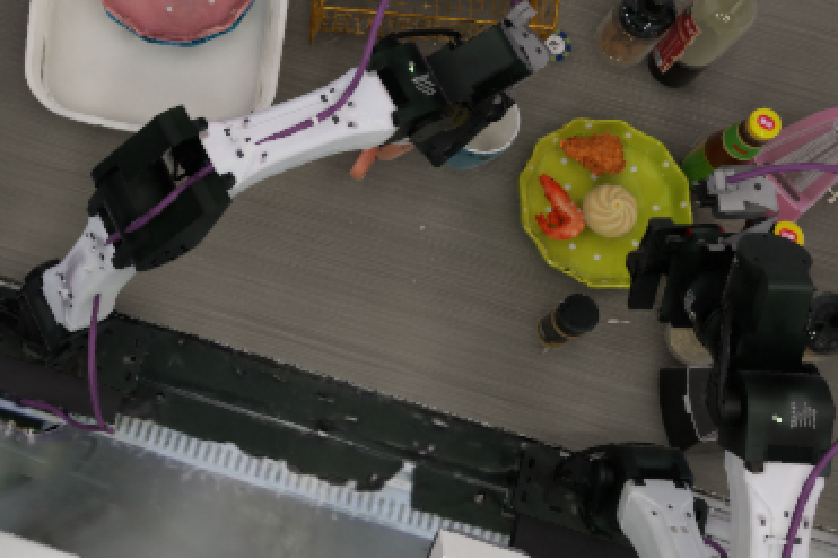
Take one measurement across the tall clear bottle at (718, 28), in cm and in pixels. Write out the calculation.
Actual span ~ 6.4 cm
Edges: (691, 1), (734, 44)
Span in pixels = sqrt((734 - 691)**2 + (44 - 1)**2) = 61 px
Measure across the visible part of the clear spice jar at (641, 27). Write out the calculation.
Actual span ~ 6.5 cm
Edges: (616, 3), (657, 43)
Span in pixels = sqrt((657 - 616)**2 + (43 - 3)**2) = 57 px
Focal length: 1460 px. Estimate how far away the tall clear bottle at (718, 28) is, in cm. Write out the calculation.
Distance = focal length * actual span / span in pixels = 1460 * 6.4 / 61 = 153.2 cm
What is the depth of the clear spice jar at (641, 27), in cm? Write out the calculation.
Distance = focal length * actual span / span in pixels = 1460 * 6.5 / 57 = 166.5 cm
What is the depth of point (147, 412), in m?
1.557
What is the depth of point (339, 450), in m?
1.555
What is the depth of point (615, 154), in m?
1.634
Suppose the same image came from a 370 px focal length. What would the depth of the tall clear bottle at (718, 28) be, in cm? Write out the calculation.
Distance = focal length * actual span / span in pixels = 370 * 6.4 / 61 = 38.8 cm
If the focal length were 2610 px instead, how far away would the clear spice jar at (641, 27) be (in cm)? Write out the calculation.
Distance = focal length * actual span / span in pixels = 2610 * 6.5 / 57 = 297.6 cm
